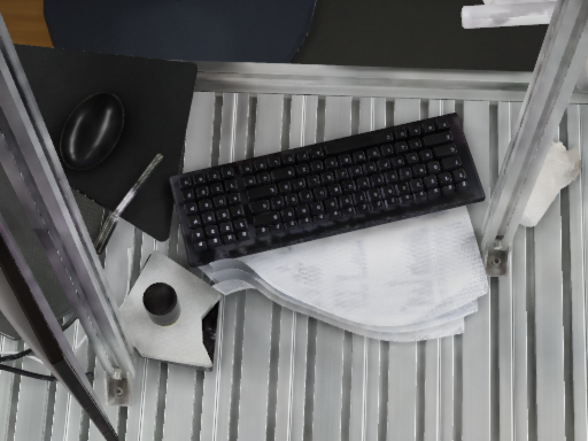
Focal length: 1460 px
The scene depth at the black computer mouse @ (98, 115) is 5.4 ft.
Seen from the camera, the black keyboard @ (265, 203) lies at a depth of 5.4 ft.
The estimated depth of the emergency stop button @ (169, 300) from the camera is 5.0 ft.
The depth of the surface at (63, 109) is 5.6 ft.
The camera sees the surface at (178, 368) at a depth of 5.2 ft.
The surface at (539, 334) has a depth from the camera of 5.2 ft.
Relative to the camera, the surface at (175, 118) sits at a depth of 5.6 ft.
